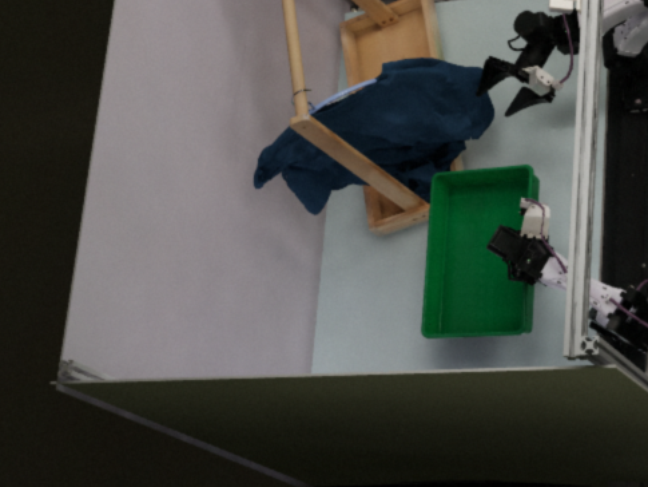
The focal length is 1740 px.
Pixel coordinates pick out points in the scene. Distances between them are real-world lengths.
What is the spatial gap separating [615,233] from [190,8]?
1.052 metres

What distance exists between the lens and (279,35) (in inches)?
160.04

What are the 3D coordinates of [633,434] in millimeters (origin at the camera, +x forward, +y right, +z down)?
(3186, 568, 350)

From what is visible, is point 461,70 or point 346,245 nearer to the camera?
point 461,70

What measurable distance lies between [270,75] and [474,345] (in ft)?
2.546

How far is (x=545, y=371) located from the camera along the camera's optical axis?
279.9 centimetres

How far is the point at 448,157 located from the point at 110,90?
2.888 ft

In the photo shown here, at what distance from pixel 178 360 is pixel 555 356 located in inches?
32.41

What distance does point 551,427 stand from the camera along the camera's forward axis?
10.499 feet

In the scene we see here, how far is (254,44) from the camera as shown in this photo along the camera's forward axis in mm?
3958

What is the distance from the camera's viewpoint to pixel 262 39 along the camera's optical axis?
13.097ft

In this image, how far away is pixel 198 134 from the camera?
3724 mm

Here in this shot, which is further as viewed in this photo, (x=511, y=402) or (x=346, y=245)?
(x=346, y=245)

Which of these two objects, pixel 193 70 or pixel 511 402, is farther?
pixel 193 70

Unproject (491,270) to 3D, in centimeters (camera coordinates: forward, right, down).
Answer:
(380.6, 36.5, 6.1)

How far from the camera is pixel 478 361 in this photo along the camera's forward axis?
3882 millimetres

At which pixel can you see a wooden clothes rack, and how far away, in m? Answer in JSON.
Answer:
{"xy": [382, 34], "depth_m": 4.288}

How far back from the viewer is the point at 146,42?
3572 mm
